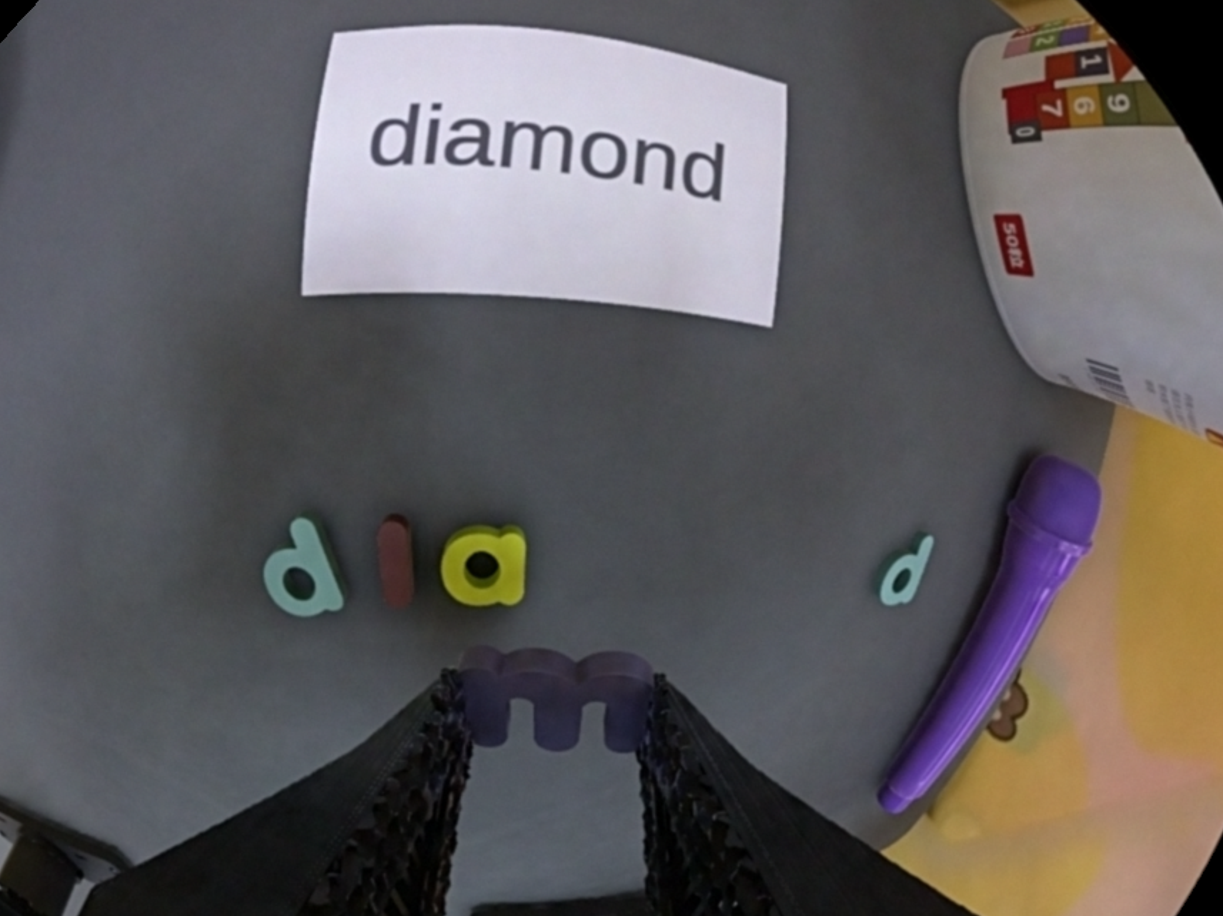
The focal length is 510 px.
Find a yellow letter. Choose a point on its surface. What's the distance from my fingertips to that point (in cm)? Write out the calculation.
Where the fingertips would meet: pixel (557, 697), depth ~ 9.5 cm
Yellow letter: pixel (510, 592), depth ~ 15.1 cm
Forward = object depth - fingertip depth = 15.1 - 9.5 = 5.6 cm
Right of the fingertips ~ -1.5 cm
Down from the fingertips ~ -1.2 cm
Straight-line distance = sqrt(forward**2 + right**2 + down**2) = sqrt(5.6**2 + (-1.5)**2 + (-1.2)**2) = 5.9 cm
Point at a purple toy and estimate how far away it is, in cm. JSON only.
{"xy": [1049, 545], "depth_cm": 14.9}
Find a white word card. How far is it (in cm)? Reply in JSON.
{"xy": [617, 147], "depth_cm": 10.9}
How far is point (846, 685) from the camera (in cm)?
20.8
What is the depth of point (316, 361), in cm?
12.2
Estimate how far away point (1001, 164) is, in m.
0.099
